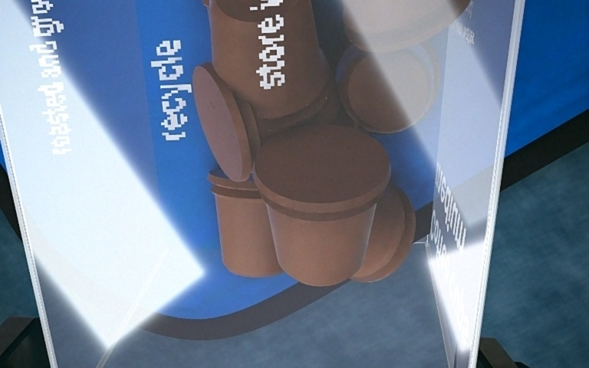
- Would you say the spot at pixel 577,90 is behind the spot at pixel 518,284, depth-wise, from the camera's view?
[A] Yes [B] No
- B
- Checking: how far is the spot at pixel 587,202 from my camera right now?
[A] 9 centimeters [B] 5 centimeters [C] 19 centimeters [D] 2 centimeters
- C
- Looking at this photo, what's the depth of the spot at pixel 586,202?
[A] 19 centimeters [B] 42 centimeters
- A
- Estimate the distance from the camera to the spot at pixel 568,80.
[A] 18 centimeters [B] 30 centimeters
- A
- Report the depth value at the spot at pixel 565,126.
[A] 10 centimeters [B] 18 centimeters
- B
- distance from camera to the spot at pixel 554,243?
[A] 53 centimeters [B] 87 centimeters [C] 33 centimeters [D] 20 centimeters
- D
